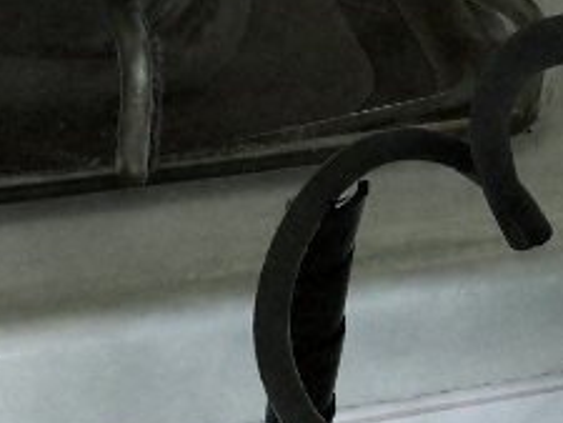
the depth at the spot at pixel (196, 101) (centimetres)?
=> 46 cm.
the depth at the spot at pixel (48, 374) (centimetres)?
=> 36 cm.
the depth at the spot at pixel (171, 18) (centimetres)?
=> 47 cm.
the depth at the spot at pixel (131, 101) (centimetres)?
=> 39 cm.
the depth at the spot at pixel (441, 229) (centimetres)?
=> 41 cm.
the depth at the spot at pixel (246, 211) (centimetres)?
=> 41 cm.
